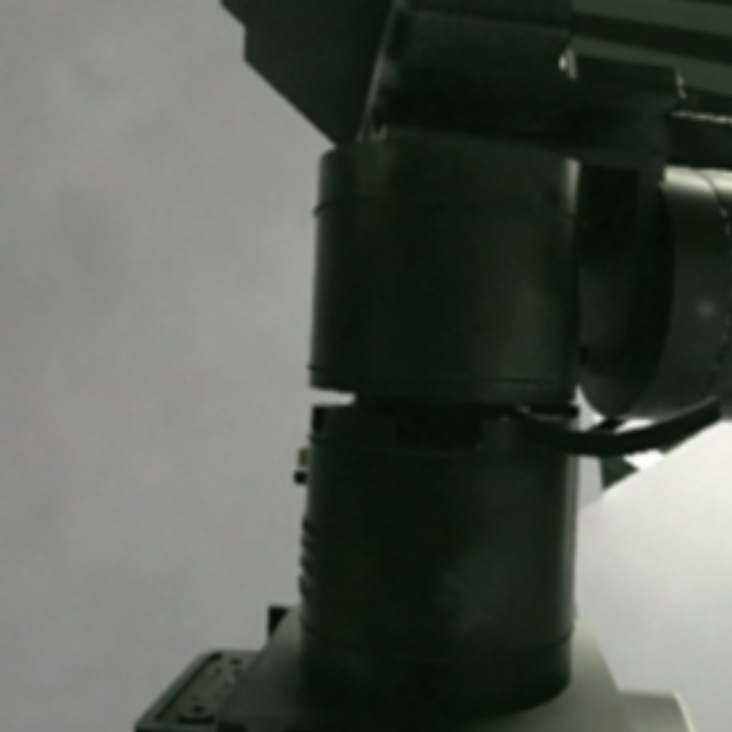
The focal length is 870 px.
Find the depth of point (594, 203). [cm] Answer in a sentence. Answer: The distance between the lens and point (594, 203) is 18.0 cm.
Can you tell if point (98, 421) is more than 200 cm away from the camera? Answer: No.
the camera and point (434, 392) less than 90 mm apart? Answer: No.
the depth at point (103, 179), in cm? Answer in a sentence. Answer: The distance between the lens and point (103, 179) is 60.6 cm.
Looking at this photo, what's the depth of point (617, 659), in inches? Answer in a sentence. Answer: Point (617, 659) has a depth from the camera of 31.9 in.
